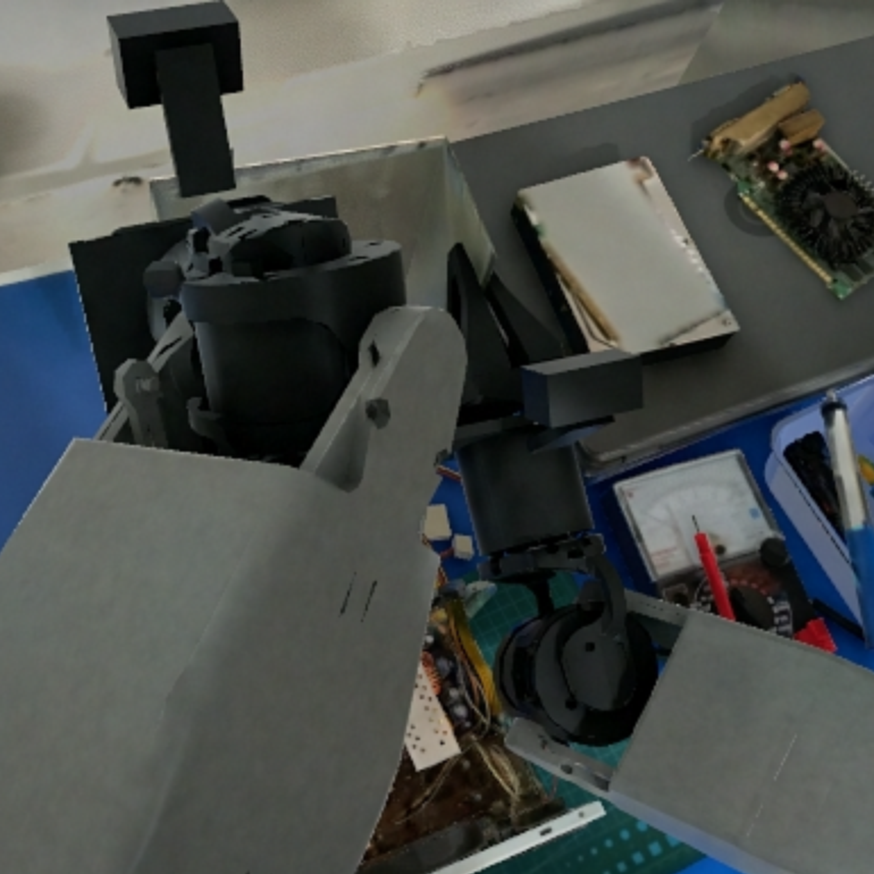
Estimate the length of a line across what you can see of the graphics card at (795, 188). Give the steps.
Actual size ≈ 14.6 cm
Opposite edges: (744, 115), (862, 284)
Size in pixels = √((862 - 744)² + (284 - 115)²) = 206 px
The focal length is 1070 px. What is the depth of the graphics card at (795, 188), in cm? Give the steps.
Distance = focal length × actual size / size in pixels = 1070 × 14.6 / 206 = 75.8 cm
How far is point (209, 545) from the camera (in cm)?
24.0
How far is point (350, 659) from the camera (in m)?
0.26
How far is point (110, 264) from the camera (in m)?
0.39
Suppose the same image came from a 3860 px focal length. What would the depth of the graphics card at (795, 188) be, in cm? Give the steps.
Distance = focal length × actual size / size in pixels = 3860 × 14.6 / 206 = 273.6 cm
